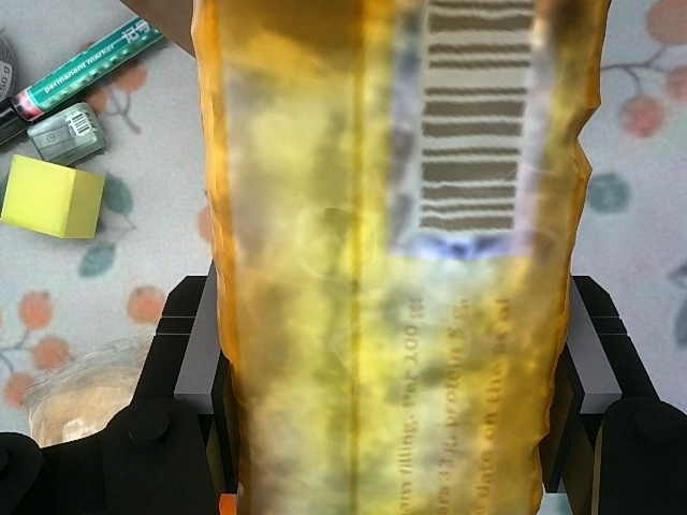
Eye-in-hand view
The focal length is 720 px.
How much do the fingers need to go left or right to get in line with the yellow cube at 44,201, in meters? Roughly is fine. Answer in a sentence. I need to move sideways to line up with the yellow cube at 44,201, and the move is 0.16 meters left.
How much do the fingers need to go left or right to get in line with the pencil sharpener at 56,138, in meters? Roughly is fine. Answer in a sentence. I need to move sideways to line up with the pencil sharpener at 56,138, and the move is 0.16 meters left.
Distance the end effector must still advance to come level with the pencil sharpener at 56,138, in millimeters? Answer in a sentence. Along where the gripper points, the separation between its tips and the pencil sharpener at 56,138 is 244 millimeters.
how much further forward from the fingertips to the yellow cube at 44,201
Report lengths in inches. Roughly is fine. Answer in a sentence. Moving straight along its axis, the tool tip reaches the level of the yellow cube at 44,201 after 8 inches.
